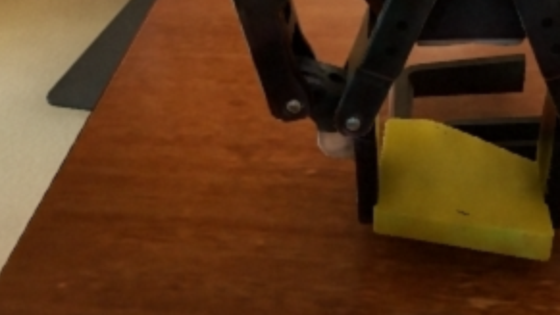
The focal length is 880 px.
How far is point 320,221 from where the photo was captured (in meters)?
0.33

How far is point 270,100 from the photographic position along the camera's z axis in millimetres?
273

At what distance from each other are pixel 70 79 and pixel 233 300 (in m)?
1.63

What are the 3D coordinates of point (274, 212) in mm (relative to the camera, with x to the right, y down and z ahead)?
(-2, 21, 332)

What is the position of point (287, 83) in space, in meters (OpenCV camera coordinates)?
(0.002, -0.022, 0.268)

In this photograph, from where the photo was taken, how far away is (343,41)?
0.43 metres

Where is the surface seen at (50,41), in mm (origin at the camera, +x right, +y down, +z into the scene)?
(-537, -272, 2043)

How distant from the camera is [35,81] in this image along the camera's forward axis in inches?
75.03

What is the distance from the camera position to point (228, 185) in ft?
1.14

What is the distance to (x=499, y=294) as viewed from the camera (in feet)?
0.95

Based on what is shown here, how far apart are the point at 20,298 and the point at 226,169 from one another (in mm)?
96

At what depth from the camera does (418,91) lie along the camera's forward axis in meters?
0.36

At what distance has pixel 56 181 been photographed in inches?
14.14

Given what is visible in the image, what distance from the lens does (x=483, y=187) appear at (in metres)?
0.29
